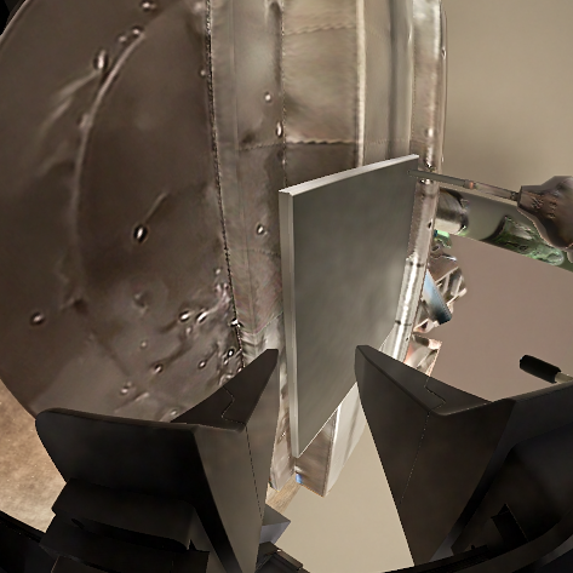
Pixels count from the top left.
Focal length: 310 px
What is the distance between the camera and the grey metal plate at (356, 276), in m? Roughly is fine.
0.12 m.
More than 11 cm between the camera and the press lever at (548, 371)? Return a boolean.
True
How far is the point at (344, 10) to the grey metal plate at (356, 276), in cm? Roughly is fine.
11 cm.
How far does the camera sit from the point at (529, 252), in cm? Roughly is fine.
31 cm.
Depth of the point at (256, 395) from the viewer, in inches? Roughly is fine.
3 in.
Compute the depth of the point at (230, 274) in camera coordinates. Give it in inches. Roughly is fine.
5 in.
